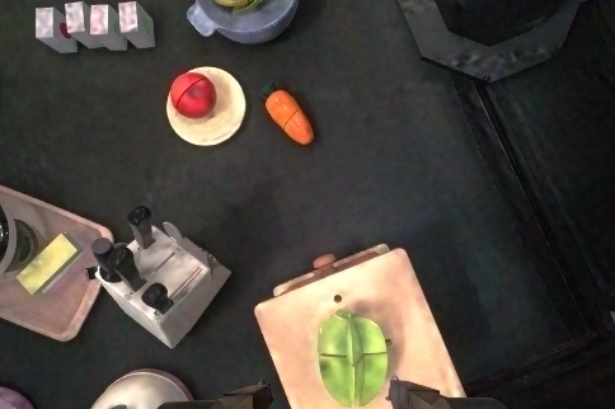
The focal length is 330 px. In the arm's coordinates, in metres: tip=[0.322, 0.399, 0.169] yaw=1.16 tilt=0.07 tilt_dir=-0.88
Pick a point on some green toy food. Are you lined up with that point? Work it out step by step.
Green toy food: pixel (341, 325)
Where the gripper would land: (331, 340)
Error right in the picture ≈ 0.007 m
Error up in the picture ≈ 0.012 m
Picture right, in the arm's axes = (cos(yaw), sin(yaw)) = (cos(1.16), sin(1.16)) = (0.399, 0.917)
Picture up, in the arm's axes = (-sin(yaw), cos(yaw)) = (-0.917, 0.399)
Move = error right × picture right + error up × picture up = 0.007 × (0.399, 0.917) + 0.012 × (-0.917, 0.399) = (-0.008, 0.011) m
Goal = tip + move = (0.322, 0.399) + (-0.008, 0.011) = (0.314, 0.410) m
Distance to move = √((-0.008)² + 0.011²) = 0.014 m
Lined up (within 0.02 m)? 0.014 < 0.02, so yes
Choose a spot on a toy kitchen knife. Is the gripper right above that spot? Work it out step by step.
Toy kitchen knife: pixel (125, 258)
Where the gripper would land: (331, 340)
Error right in the picture ≈ -0.151 m
Error up in the picture ≈ 0.066 m
Picture right, in the arm's axes = (cos(yaw), sin(yaw)) = (cos(1.16), sin(1.16)) = (0.399, 0.917)
Picture up, in the arm's axes = (-sin(yaw), cos(yaw)) = (-0.917, 0.399)
Move = error right × picture right + error up × picture up = -0.151 × (0.399, 0.917) + 0.066 × (-0.917, 0.399) = (-0.121, -0.112) m
Goal = tip + move = (0.322, 0.399) + (-0.121, -0.112) = (0.201, 0.287) m
Distance to move = √((-0.121)² + (-0.112)²) = 0.165 m
Lined up (within 0.02 m)? 0.165 ≥ 0.02, so no
